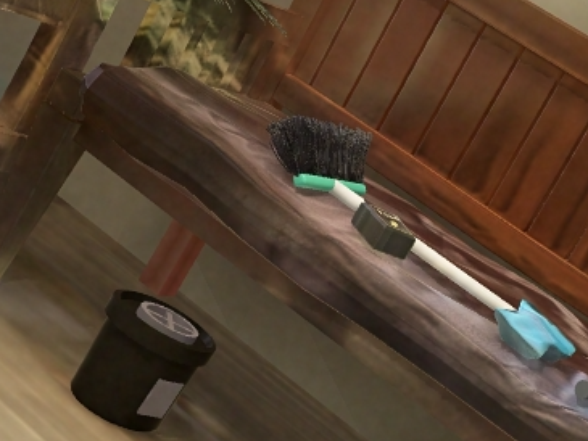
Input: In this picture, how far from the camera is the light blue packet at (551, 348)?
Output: 2.12 m
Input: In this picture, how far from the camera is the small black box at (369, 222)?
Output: 2.25 m
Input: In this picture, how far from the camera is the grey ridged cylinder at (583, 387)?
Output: 2.03 m
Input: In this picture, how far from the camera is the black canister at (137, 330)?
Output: 2.28 m
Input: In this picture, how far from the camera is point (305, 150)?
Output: 2.33 m
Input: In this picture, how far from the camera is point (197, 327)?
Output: 2.40 m
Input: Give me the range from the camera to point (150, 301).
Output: 2.40 m
